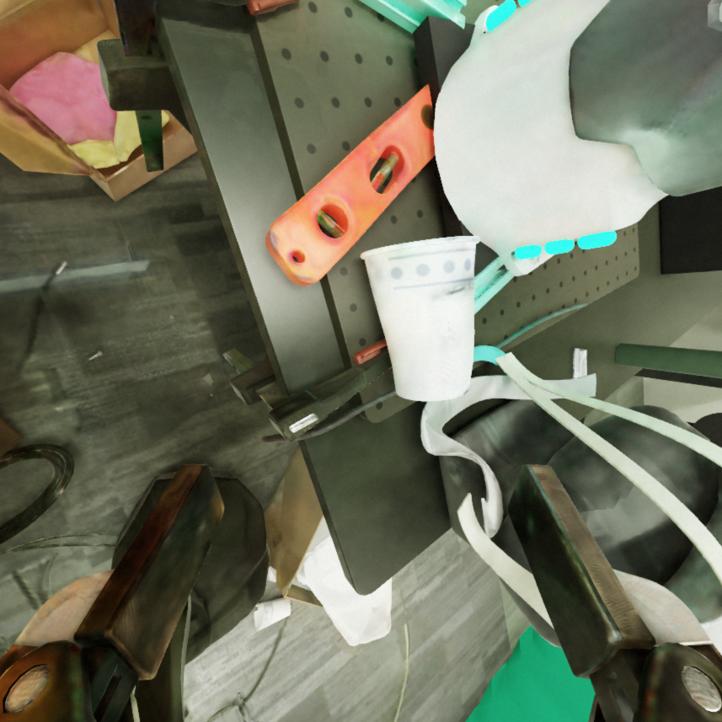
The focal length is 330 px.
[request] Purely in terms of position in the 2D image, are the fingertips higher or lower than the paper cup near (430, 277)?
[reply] The fingertips are lower in the 2D image.
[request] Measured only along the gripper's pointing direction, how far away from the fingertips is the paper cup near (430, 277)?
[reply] Looks like 9.9 centimetres.
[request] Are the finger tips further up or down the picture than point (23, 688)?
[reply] In the picture, the finger tips appear further up.
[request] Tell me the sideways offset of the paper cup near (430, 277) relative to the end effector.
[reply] 3.4 centimetres right, approximately.
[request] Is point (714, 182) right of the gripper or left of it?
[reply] Right, no doubt.
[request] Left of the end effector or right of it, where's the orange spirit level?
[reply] Left, that's it.
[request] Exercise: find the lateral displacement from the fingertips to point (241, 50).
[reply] 7.5 centimetres left, roughly.
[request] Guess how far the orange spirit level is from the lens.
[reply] Around 20.3 centimetres.
